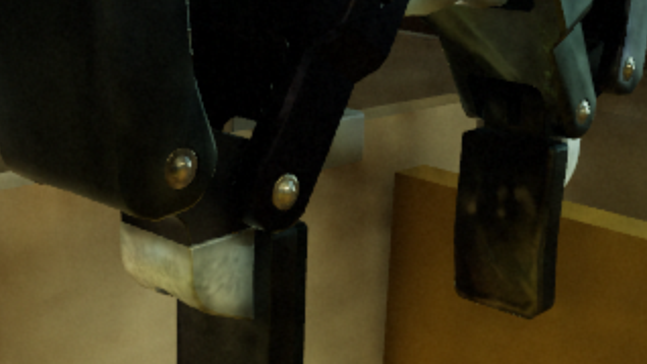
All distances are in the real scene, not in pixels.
Length of the straight line joining the spot at 15,43 and the spot at 493,159? Reply in plain English.
They're about 10.7 cm apart.
I need to know: is the spot at 493,159 nearer the camera than the spot at 210,251 is? Yes or no?
No.
Which is at less depth: the spot at 245,360 or the spot at 493,23? Reply in plain English.
The nearer one is the spot at 245,360.
How far does the spot at 15,43 lie from the point of view of this shot? Reply in plain English.
Approximately 12.6 cm.
Less than 30 cm from the camera: is that where the spot at 485,96 is? Yes or no?
Yes.
